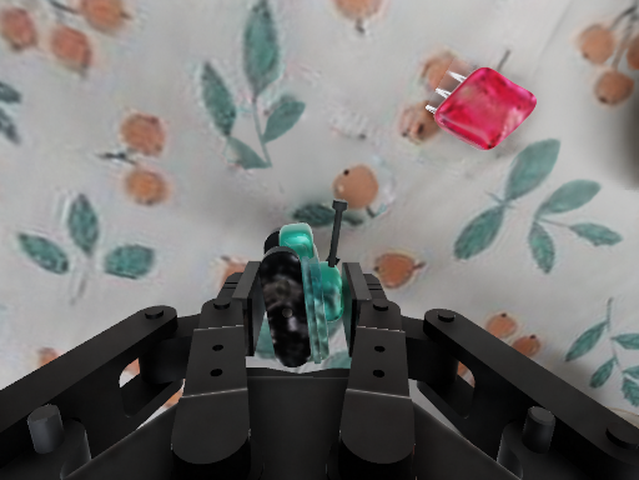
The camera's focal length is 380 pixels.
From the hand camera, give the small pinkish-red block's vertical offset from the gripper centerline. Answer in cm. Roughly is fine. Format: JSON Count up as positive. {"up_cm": 7}
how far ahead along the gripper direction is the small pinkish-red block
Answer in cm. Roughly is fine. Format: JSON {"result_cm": 6}
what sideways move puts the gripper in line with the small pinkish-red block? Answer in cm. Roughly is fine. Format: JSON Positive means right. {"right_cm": 10}
